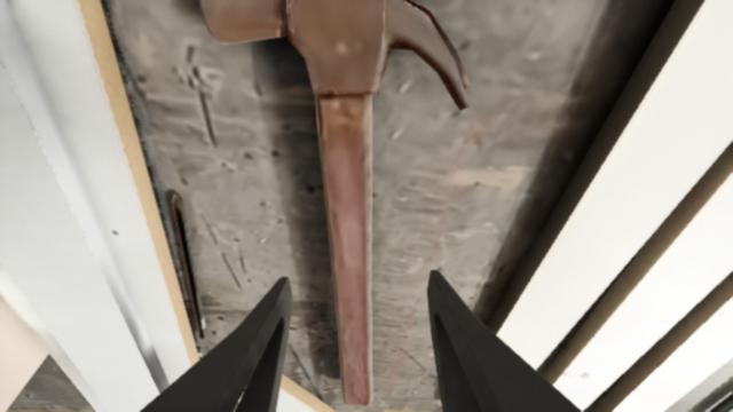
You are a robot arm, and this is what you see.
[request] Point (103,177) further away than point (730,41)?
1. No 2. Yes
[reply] 2.
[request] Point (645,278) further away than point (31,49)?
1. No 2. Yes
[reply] 2.
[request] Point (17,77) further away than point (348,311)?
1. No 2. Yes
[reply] 1.
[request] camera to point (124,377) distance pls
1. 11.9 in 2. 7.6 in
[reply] 1.
